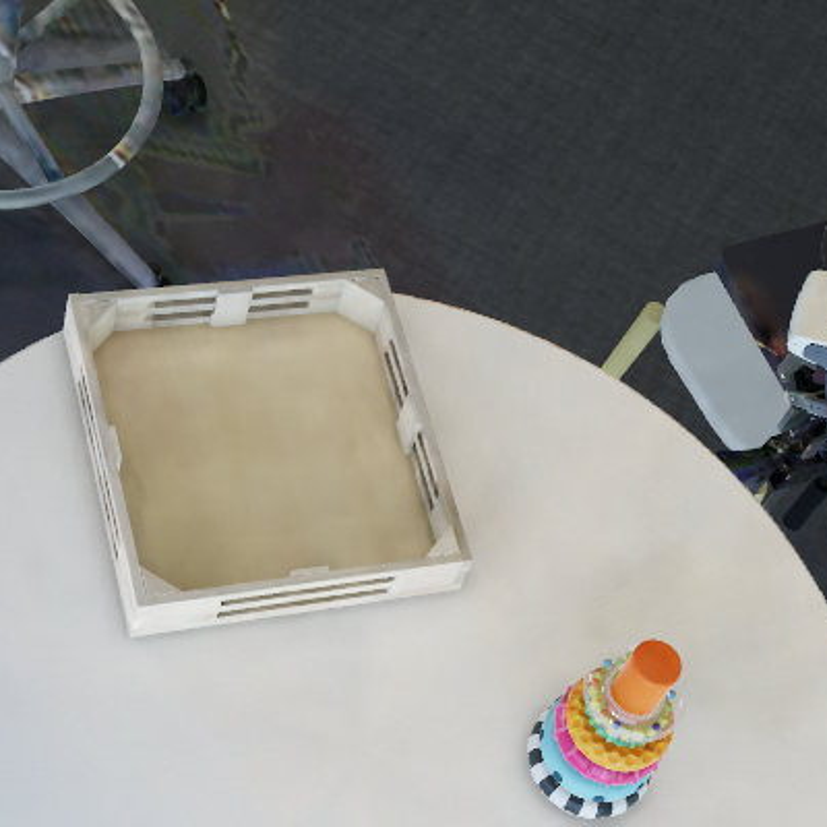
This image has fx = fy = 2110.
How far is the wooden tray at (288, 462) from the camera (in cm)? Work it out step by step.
Actual size: about 28.7 cm
Edges: (93, 466), (429, 417)
Size in pixels = sqrt((429 - 93)^2 + (466 - 417)^2) = 340 px
Depth = focal length * actual size / size in pixels = 2110 * 28.7 / 340 = 178.1 cm
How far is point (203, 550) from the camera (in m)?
1.752
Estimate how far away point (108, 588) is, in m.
1.714
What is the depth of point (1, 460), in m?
1.748
